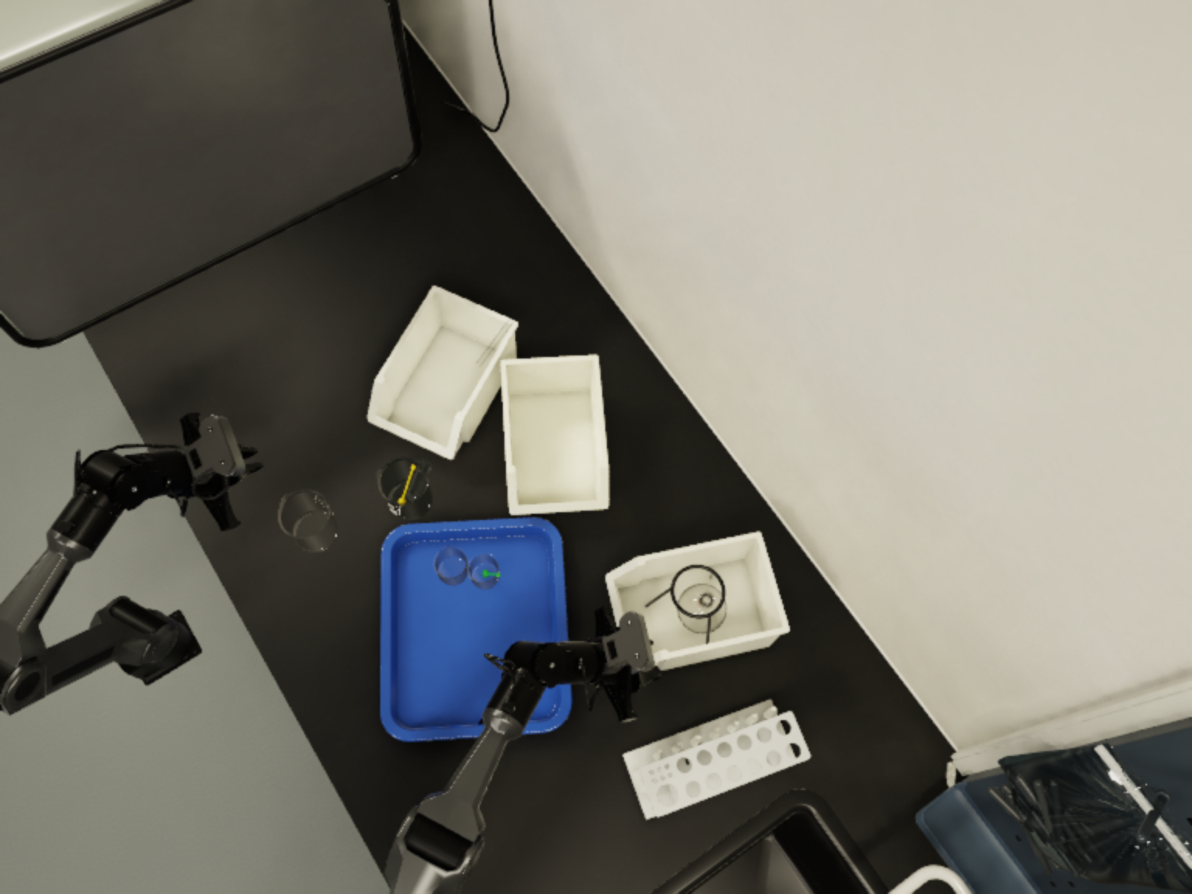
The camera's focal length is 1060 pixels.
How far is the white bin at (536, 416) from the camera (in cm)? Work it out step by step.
Actual size ≈ 24.9 cm
Edges: (551, 357), (559, 512)
Apparent size = sqrt((559 - 551)^2 + (512 - 357)^2) = 155 px
Depth = focal length * actual size / apparent size = 1060 * 24.9 / 155 = 170.3 cm
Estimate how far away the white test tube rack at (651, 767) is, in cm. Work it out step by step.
Actual size ≈ 25.6 cm
Edges: (635, 787), (798, 726)
Apparent size = sqrt((798 - 635)^2 + (787 - 726)^2) = 174 px
Depth = focal length * actual size / apparent size = 1060 * 25.6 / 174 = 156.0 cm
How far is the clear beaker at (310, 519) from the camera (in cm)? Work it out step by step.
Actual size ≈ 7.6 cm
Edges: (284, 532), (330, 510)
Apparent size = sqrt((330 - 284)^2 + (532 - 510)^2) = 51 px
Depth = focal length * actual size / apparent size = 1060 * 7.6 / 51 = 158.0 cm
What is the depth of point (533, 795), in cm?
155.5
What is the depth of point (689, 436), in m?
1.786
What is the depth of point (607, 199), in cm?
167.3
